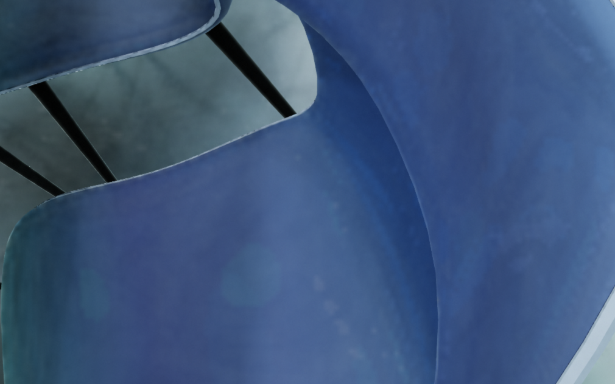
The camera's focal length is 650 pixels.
Guess how far the surface at (208, 256) is from the lens. Answer in centimetres. Number only. Answer: 60
Pick the farther one: the blue chair located at (158, 8) or the surface at (184, 356). Answer: blue chair located at (158, 8)
Say the depth of the surface at (400, 333). Answer in centimetres. Number only. Answer: 52
How far into the scene is the surface at (424, 249), counting from the camera (centimetres)? Number only. Answer: 51
How far off is the surface at (513, 285) from the blue chair located at (158, 8) (centimetres)? Number only. Answer: 64
camera to the surface at (101, 201) distance pls
Answer in centimetres. Number only. Answer: 66
Tell me the distance from the viewpoint to the surface at (513, 285). Answer in centimetres. Number only. Answer: 23
How far is the surface at (101, 201) located from the surface at (400, 333) (centimetres)? Number only. Answer: 33
